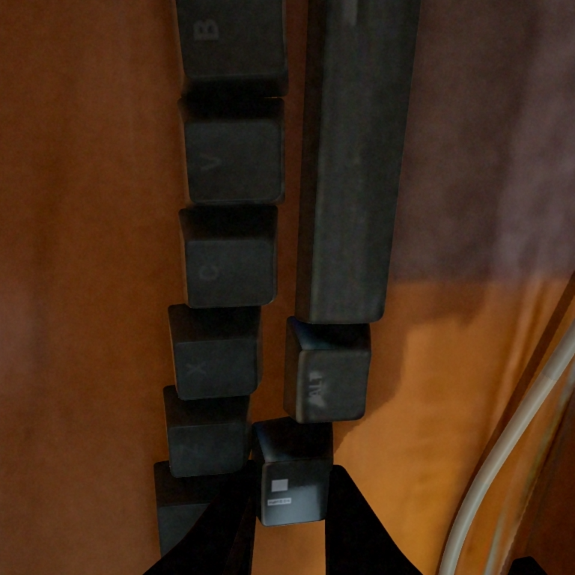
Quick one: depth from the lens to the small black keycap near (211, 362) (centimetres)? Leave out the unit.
9
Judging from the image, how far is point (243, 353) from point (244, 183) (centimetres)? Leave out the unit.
3
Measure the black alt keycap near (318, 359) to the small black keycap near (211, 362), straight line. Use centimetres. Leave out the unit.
2
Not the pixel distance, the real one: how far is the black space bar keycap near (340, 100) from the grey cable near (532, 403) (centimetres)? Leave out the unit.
9
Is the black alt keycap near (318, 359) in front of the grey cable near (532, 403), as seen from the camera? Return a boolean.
True
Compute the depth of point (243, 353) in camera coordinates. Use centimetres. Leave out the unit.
9
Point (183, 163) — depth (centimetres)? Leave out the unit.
8
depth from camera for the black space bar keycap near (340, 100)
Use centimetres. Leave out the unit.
7
